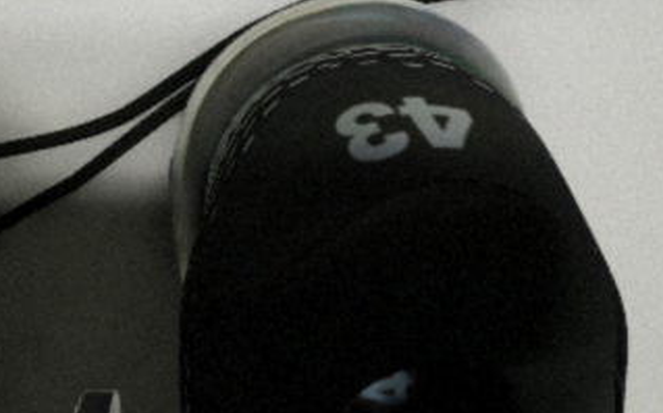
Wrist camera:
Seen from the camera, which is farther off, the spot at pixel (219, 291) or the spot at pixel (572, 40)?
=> The spot at pixel (572, 40).
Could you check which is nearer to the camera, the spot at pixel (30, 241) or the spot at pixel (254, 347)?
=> The spot at pixel (254, 347).
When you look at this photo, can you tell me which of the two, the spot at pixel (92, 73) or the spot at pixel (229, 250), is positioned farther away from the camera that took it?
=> The spot at pixel (92, 73).
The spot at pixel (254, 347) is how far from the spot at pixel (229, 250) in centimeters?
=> 1.6 centimetres.
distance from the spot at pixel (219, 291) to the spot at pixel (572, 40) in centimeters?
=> 12.5 centimetres.
